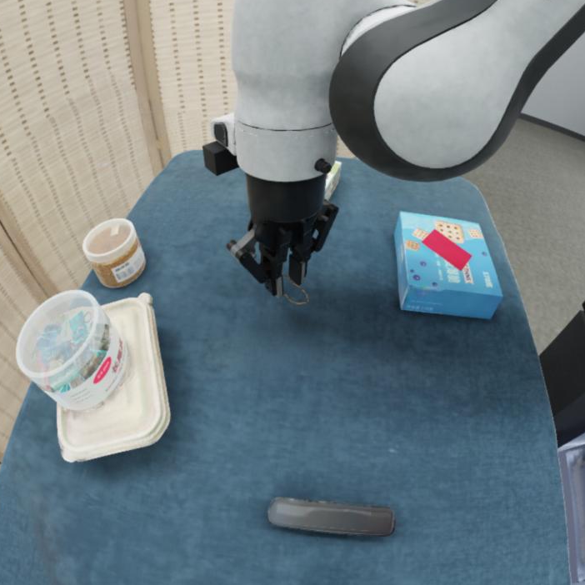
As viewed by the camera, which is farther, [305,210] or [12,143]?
[12,143]

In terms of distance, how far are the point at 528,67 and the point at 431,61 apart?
53mm

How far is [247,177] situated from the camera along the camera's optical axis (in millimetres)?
308

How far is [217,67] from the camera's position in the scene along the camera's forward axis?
0.795 meters

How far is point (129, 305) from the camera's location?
0.399m

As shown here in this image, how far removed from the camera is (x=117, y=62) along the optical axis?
0.707 m

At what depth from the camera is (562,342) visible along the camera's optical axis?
1.681 ft

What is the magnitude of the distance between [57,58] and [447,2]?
865 mm

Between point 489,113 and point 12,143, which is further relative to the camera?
point 12,143

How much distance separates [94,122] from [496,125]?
932 millimetres

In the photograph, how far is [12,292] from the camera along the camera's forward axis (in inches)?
29.29

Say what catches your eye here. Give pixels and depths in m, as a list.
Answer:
- blue cookie box [472, 297]: 0.433 m
- red rectangle [451, 251]: 0.475 m
- dark grey stapler [357, 517]: 0.265 m
- clear plastic jar [108, 367]: 0.292 m

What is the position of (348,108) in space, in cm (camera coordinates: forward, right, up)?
(16.1, 2.6, 9.2)

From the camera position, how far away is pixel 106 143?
0.817 meters

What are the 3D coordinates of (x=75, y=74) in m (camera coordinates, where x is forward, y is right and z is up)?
(0.637, -0.524, 0.517)

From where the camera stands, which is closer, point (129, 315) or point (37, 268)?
point (129, 315)

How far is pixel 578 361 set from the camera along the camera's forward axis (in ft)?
1.478

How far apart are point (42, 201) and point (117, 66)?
0.385m
